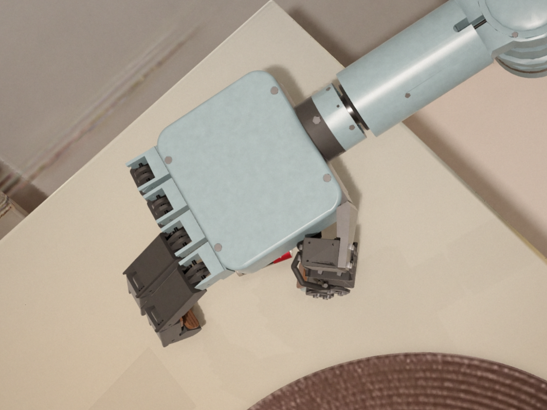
**Tell me the distance from the camera to the point at (x=195, y=196). In cm, please. Digits only.**
81.8

**What's the camera depth reading for the point at (x=464, y=44), in cm? Digits only.**
78.0

**I'd like to know the distance between the point at (x=180, y=160) and the point at (x=195, y=196). In cm, please. Digits only.**
2.6

